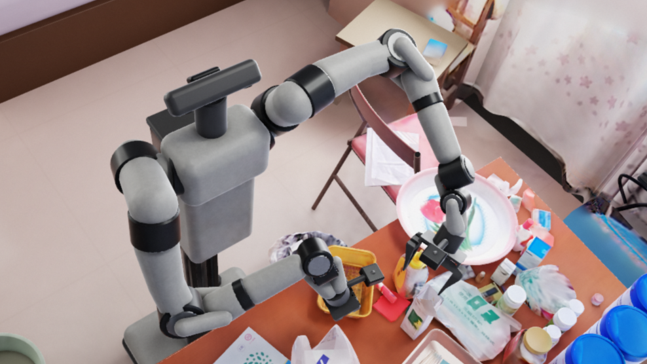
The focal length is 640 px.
**distance from the open white carton near 424,313 to the folding chair near 373,120 in m? Number only.**
0.8

**Tell me how far it is between pixel 336,213 and pixel 566,105. (in m) Number only.**
1.1

**Estimate how far pixel 476,325 lies from pixel 564,59 in the physical scene. (in m) Number only.**
1.5

**For this photo, is the open white carton near 424,313 or pixel 566,105 closer to the camera?**
open white carton near 424,313

**distance pixel 431,16 and pixel 294,67
(in m) Number only.**
0.7

